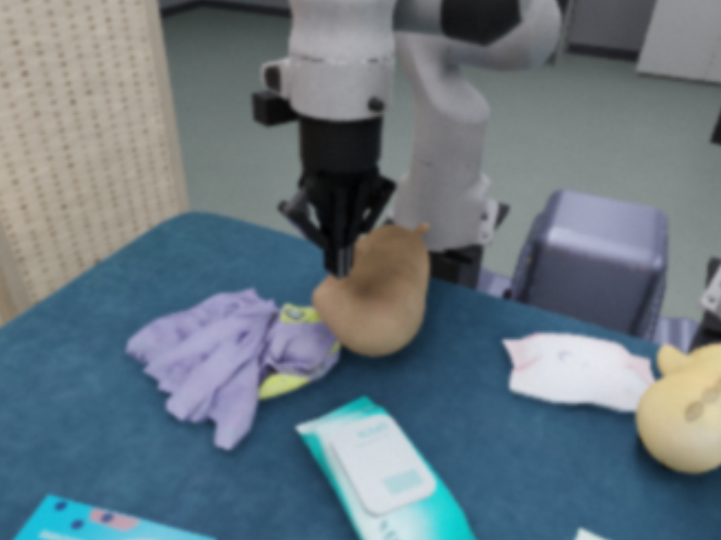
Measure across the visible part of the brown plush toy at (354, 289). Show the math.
Physical size ≈ 13.9 cm
Endpoints: (315, 289), (427, 289)
Size in the image = 427 − 315 = 112 px
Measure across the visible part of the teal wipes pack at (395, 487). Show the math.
Physical size ≈ 9.0 cm
Endpoints: (348, 514), (431, 467)
Size in the image = √((431 − 348)² + (514 − 467)²) = 95 px
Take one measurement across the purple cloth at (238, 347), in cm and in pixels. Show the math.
Physical size ≈ 19.2 cm
Endpoints: (167, 404), (291, 305)
Size in the image = √((291 − 167)² + (404 − 305)²) = 159 px
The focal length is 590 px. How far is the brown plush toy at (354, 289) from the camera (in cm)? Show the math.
Distance = focal length × physical size ÷ size in the image = 590 × 13.9 ÷ 112 = 73.2 cm
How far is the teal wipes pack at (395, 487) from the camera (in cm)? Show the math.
Distance = focal length × physical size ÷ size in the image = 590 × 9.0 ÷ 95 = 55.9 cm
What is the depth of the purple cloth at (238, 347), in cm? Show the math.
Distance = focal length × physical size ÷ size in the image = 590 × 19.2 ÷ 159 = 71.2 cm
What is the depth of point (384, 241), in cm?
75.4
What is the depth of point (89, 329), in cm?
78.4
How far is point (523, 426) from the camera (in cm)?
66.4
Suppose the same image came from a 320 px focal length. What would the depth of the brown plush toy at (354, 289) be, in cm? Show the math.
Distance = focal length × physical size ÷ size in the image = 320 × 13.9 ÷ 112 = 39.7 cm
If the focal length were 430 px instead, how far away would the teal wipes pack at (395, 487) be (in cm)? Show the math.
Distance = focal length × physical size ÷ size in the image = 430 × 9.0 ÷ 95 = 40.7 cm
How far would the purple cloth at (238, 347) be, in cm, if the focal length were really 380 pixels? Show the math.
Distance = focal length × physical size ÷ size in the image = 380 × 19.2 ÷ 159 = 45.9 cm
